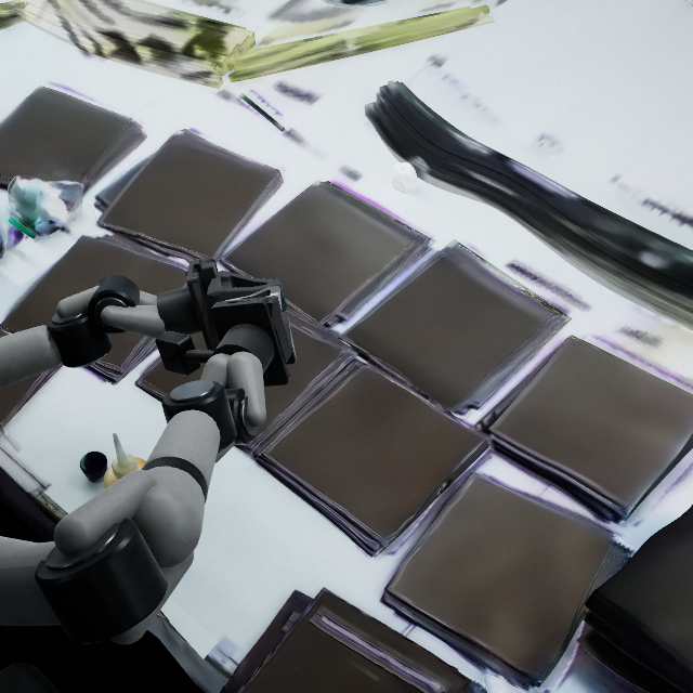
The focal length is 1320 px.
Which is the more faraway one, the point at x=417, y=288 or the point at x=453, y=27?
My answer is the point at x=453, y=27.
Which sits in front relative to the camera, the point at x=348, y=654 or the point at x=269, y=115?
The point at x=348, y=654, I think.
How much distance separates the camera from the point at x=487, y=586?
I'd say 1.56 m.
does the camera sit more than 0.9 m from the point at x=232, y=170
Yes
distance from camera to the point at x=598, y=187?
Close to 1.99 m.
